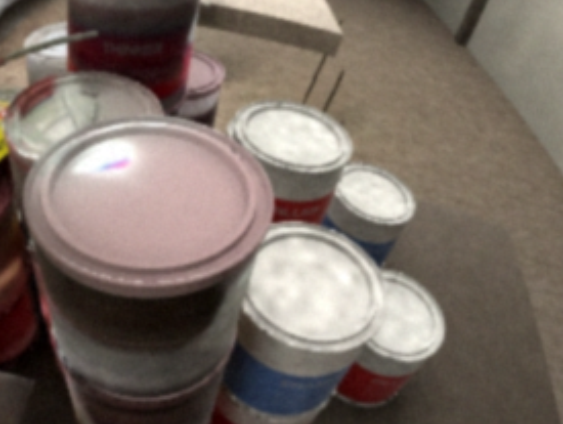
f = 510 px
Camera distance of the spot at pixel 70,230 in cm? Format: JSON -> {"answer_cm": 19.5}
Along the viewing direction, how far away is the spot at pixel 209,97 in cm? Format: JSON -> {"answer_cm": 53.2}
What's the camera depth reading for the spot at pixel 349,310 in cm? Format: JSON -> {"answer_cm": 33.5}
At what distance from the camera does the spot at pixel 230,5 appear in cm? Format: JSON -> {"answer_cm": 141.5}
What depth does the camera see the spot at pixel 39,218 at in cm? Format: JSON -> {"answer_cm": 19.5}
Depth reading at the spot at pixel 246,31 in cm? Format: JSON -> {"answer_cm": 145.2}
